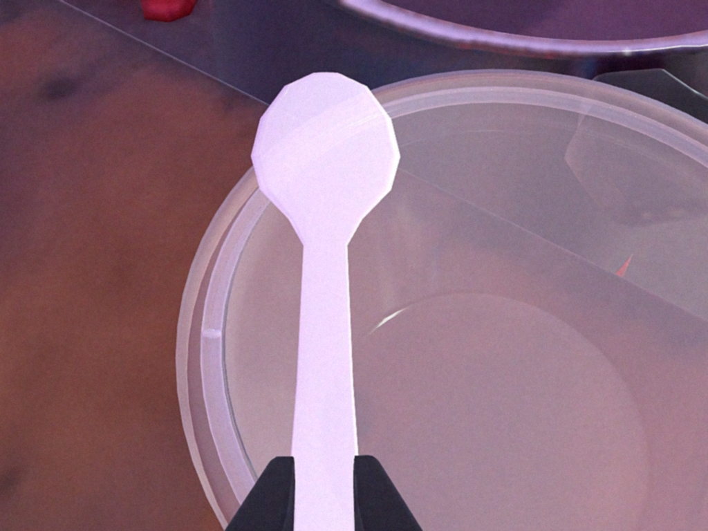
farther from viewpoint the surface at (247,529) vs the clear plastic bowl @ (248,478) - The clear plastic bowl @ (248,478)
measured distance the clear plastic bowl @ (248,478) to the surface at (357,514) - 42 mm
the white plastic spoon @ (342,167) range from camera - 145 mm
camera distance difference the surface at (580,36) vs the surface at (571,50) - 133 mm
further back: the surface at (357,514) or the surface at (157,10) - The surface at (157,10)
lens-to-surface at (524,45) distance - 280 mm
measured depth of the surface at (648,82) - 291 mm
